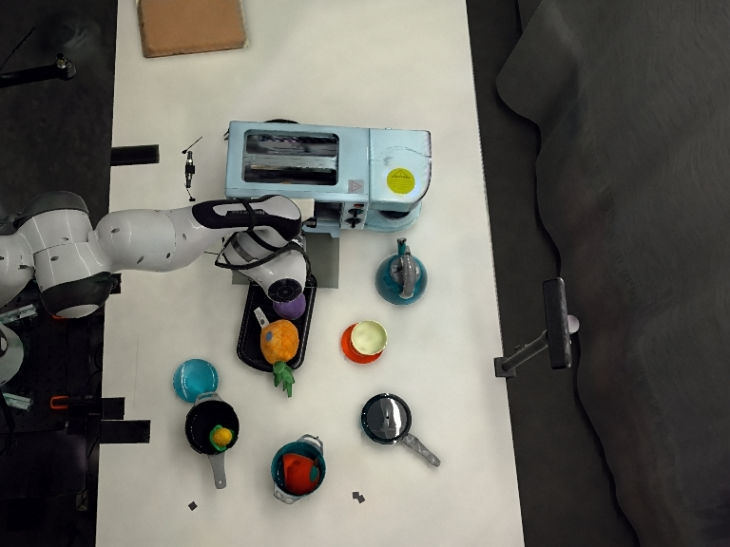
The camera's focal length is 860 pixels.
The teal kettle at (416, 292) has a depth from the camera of 1.99m.
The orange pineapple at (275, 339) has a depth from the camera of 1.89m.
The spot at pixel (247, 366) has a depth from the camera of 1.95m.
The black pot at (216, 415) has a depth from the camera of 1.89m.
